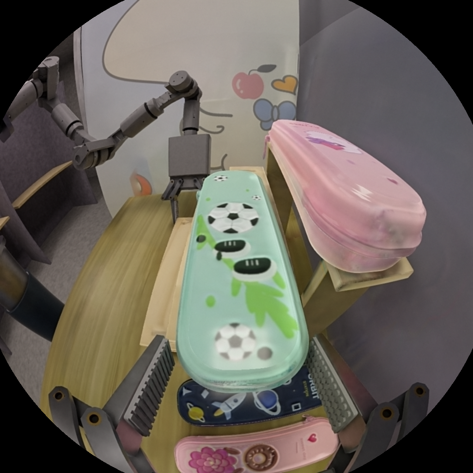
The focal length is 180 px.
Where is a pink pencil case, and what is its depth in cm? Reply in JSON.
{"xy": [351, 215], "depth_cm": 6.0}
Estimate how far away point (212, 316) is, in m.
0.08
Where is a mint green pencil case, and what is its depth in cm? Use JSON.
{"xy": [242, 288], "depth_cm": 9.5}
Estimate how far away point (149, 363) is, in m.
0.06
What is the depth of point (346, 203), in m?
0.06
